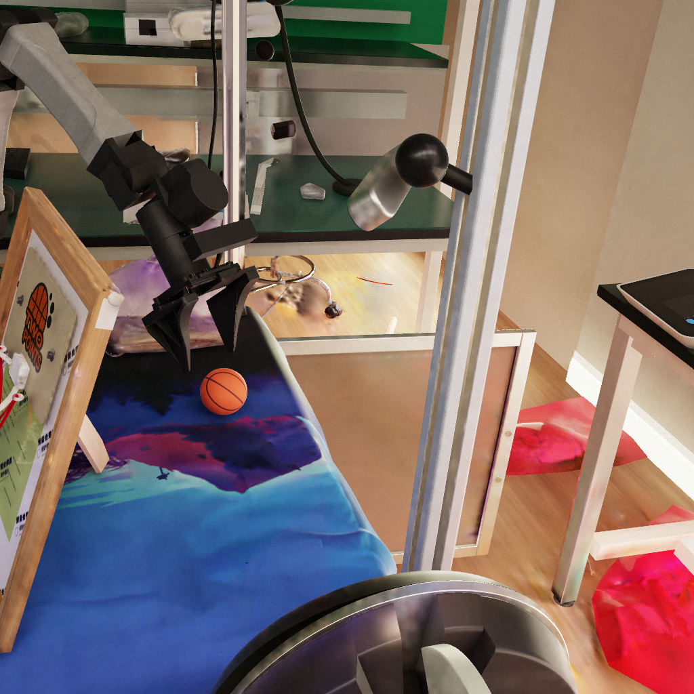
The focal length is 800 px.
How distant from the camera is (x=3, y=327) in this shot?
805mm

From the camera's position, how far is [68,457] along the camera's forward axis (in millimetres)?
642

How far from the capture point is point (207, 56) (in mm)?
1791

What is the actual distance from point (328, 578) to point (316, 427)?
0.994 feet

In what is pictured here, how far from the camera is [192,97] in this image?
2.037 m

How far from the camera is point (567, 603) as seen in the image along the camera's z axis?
1.816m

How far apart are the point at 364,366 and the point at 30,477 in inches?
33.30

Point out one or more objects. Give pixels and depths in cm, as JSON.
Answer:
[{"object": "orange basketball", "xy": [217, 395], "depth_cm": 101.5}]

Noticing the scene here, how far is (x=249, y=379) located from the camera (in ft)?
3.733

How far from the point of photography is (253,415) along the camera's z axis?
1059 mm

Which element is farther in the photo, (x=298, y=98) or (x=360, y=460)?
(x=298, y=98)

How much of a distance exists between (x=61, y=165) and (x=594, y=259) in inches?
64.69

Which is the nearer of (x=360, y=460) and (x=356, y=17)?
(x=360, y=460)

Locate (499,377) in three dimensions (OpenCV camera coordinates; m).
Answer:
(0.298, 0.060, 1.561)

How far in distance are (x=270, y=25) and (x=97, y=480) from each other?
1074 millimetres

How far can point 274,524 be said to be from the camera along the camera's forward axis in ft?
2.871

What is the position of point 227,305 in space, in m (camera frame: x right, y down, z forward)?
(-0.156, -0.054, 1.046)

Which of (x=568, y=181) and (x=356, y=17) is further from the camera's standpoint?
(x=568, y=181)
